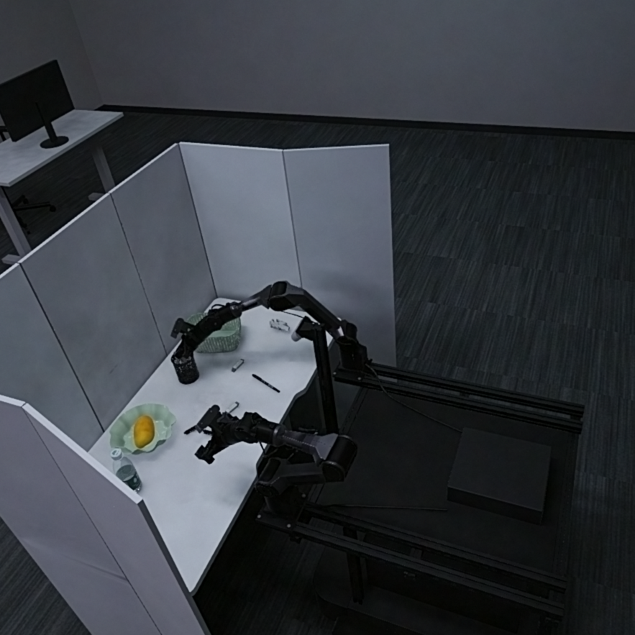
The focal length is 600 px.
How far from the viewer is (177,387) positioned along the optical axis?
2.21 metres

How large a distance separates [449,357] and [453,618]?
5.015ft

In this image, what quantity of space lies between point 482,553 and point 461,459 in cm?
27.3

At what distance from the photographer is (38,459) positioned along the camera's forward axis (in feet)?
4.39

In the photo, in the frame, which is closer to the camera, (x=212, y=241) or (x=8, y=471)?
(x=8, y=471)

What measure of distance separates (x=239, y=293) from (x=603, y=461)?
1.76 meters

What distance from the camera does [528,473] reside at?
168.8 cm

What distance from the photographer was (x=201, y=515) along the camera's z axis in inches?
69.79

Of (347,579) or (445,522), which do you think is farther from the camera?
(347,579)

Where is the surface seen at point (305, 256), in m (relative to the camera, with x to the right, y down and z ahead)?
(-0.047, -0.235, 2.301)

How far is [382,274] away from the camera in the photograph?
7.595ft

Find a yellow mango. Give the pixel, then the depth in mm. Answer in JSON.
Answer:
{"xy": [147, 436], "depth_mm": 1984}

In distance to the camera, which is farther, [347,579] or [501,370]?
[501,370]

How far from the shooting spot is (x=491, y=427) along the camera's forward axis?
6.287ft

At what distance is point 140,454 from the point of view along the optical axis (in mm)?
1981

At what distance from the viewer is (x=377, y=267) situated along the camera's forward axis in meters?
2.30

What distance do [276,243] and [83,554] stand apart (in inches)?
48.89

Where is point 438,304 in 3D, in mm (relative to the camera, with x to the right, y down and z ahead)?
(730, -79, 3602)
